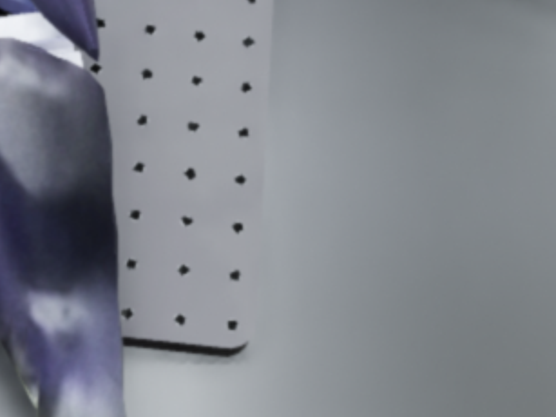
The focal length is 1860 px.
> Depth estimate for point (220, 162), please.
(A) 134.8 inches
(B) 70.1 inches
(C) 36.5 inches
C
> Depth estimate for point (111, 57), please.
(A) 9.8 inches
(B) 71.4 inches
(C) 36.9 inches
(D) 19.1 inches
C
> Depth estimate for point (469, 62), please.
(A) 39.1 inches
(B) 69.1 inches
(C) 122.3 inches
A
